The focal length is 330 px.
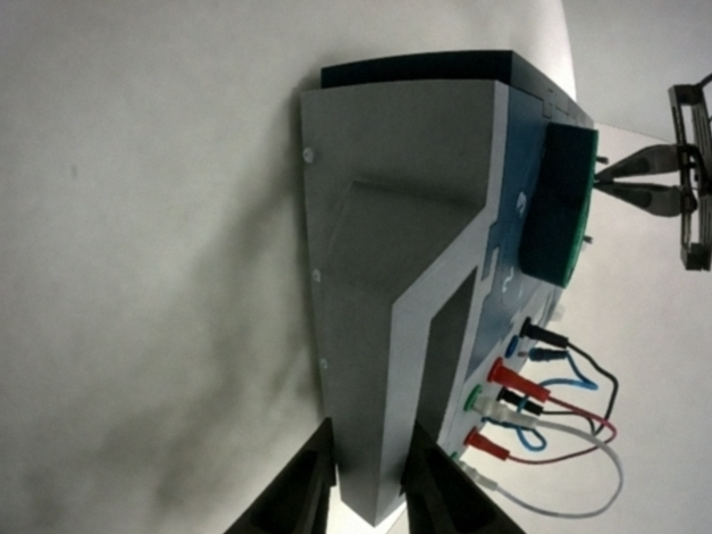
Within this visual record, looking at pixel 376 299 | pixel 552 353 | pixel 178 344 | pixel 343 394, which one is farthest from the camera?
pixel 552 353

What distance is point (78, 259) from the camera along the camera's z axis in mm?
79

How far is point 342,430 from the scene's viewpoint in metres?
0.089

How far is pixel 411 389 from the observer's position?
76 mm

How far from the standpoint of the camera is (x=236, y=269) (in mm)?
127

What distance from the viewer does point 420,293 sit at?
63mm

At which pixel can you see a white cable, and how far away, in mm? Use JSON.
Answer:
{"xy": [575, 431], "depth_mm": 101}

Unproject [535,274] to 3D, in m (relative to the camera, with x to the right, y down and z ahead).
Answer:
(0.070, 0.003, 0.113)

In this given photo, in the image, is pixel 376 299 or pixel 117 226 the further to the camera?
pixel 117 226

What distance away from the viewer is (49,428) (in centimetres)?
7.6

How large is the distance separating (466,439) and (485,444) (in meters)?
0.012

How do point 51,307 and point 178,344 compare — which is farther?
point 178,344

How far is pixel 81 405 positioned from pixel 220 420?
0.235 feet

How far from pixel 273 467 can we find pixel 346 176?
0.188 meters

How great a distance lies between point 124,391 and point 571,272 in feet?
0.635

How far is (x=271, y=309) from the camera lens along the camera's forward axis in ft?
0.483

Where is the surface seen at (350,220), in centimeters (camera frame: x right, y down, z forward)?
(-0.1, -1.2, 8.3)

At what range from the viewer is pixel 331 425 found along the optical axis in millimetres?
111
